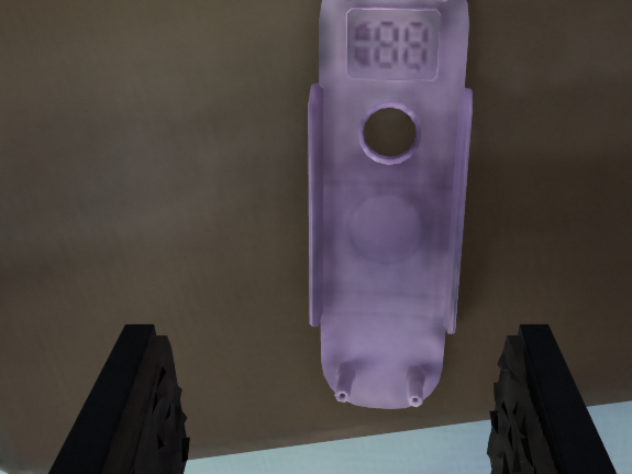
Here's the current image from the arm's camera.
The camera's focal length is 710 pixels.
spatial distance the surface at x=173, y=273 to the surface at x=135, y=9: 5.6 centimetres.
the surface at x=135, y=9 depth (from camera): 14.2 centimetres.
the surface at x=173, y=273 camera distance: 16.1 centimetres.
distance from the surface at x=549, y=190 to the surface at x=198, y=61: 7.5 centimetres.
